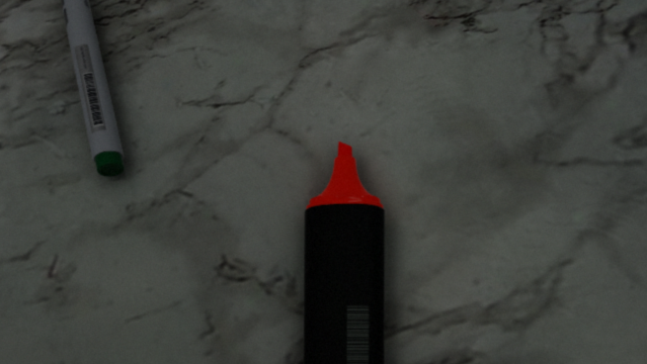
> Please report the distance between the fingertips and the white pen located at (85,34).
about 16.6 cm
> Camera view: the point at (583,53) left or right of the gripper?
right
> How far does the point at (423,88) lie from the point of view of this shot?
about 20.2 cm
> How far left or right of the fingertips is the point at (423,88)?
right by 2.8 cm
